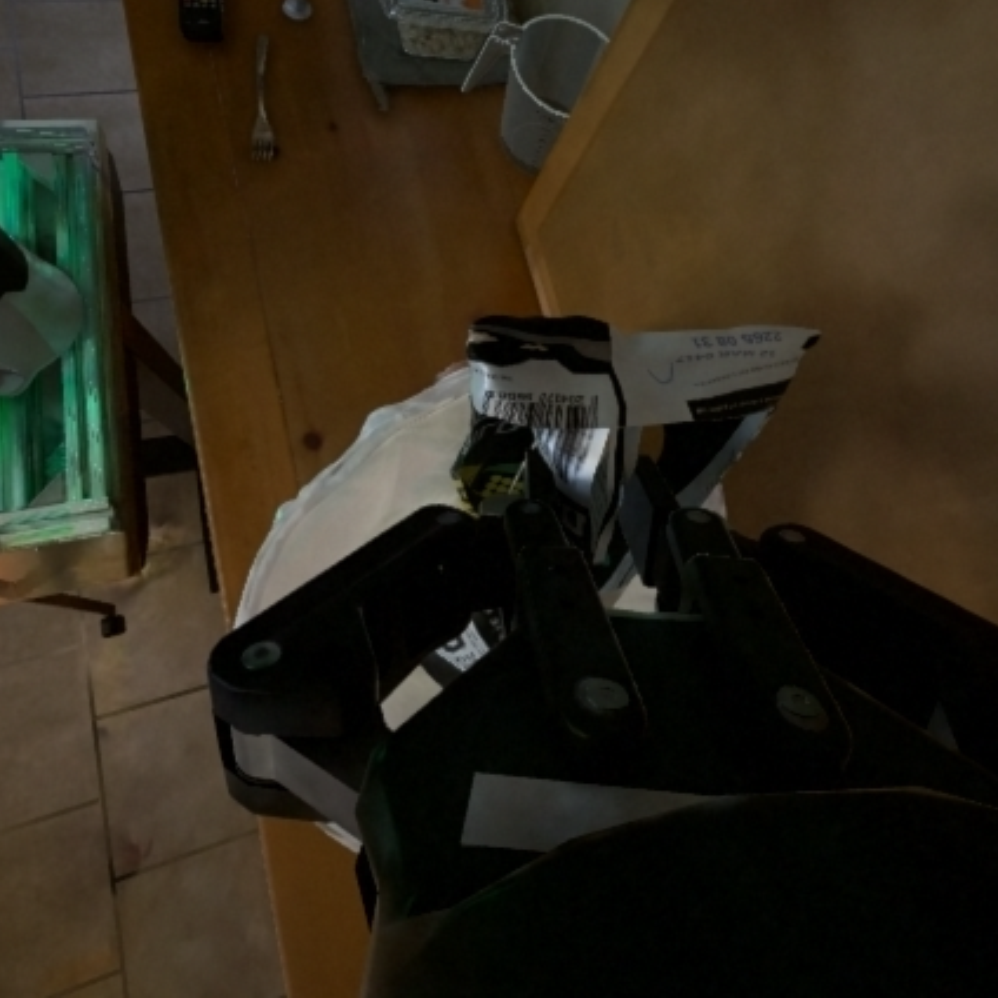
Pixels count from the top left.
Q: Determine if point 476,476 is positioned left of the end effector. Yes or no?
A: yes
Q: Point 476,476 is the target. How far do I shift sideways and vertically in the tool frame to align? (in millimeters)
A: 34 mm left, 22 mm down
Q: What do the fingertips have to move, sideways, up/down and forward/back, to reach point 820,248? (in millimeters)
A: 156 mm right, 55 mm up, 192 mm forward
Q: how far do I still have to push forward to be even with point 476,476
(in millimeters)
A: 48 mm
